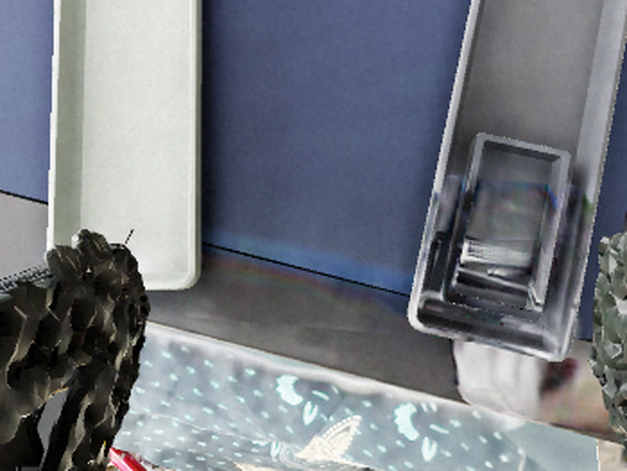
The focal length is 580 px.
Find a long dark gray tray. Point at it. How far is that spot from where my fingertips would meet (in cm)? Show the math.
Where the fingertips would meet: at (364, 283), depth: about 8.5 cm
Long dark gray tray: at (523, 199), depth: about 18.2 cm
Forward = object depth - fingertip depth = 18.2 - 8.5 = 9.7 cm
Right of the fingertips: about 5.4 cm
Down from the fingertips: about -1.4 cm
Straight-line distance = sqrt(forward^2 + right^2 + down^2) = sqrt(9.7^2 + 5.4^2 + (-1.4)^2) = 11.2 cm
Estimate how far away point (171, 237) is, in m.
0.183
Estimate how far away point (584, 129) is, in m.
0.185
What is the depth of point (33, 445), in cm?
6.4
